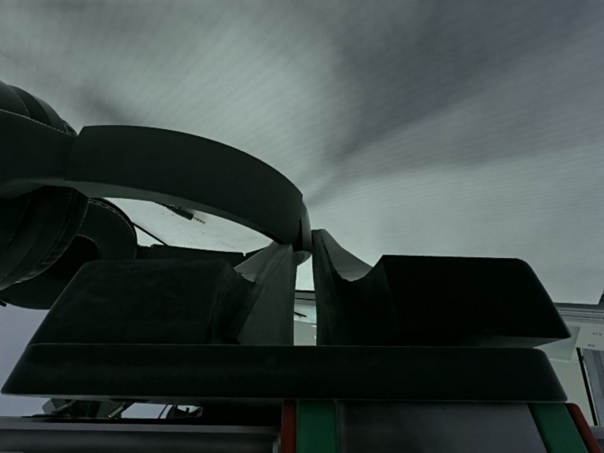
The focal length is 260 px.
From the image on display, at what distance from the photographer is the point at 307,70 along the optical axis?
0.106 m

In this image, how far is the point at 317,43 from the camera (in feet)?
0.314

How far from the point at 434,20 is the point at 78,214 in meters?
0.136

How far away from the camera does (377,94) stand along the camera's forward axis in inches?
4.29

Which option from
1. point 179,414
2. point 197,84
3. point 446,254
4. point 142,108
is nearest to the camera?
point 197,84

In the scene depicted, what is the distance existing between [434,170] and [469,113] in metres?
0.038

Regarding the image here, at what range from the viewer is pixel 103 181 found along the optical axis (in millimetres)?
69

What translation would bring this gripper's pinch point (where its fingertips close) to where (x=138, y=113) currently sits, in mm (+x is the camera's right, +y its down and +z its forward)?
(-99, -66, 8)

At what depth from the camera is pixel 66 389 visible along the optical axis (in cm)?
2.6

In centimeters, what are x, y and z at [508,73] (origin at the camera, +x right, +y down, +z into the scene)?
(7.4, -5.5, 9.1)

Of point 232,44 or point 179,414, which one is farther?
point 179,414

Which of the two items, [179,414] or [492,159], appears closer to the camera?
[492,159]

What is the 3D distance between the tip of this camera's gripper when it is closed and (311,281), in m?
0.329

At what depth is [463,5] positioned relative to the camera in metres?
0.077

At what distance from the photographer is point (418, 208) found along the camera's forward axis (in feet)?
0.587

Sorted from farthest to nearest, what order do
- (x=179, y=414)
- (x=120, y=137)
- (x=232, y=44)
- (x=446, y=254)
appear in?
(x=179, y=414), (x=446, y=254), (x=232, y=44), (x=120, y=137)

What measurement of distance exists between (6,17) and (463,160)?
0.730ft

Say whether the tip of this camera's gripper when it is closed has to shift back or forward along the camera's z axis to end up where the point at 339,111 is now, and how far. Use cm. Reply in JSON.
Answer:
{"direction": "back", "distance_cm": 2.3}

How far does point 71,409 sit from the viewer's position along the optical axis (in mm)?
475

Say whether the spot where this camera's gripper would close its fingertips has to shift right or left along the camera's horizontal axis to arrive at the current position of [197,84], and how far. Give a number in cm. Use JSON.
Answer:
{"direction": "left", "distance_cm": 5.2}

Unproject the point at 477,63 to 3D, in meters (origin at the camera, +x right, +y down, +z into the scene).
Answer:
(0.062, -0.058, 0.090)

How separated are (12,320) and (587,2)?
1.150 meters

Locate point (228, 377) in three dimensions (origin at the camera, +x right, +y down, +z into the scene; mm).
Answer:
(-8, 16, 26)

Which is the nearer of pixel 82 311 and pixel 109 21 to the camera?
pixel 82 311

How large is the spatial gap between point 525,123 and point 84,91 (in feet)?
0.727

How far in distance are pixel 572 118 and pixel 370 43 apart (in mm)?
86

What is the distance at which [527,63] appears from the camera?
87 millimetres
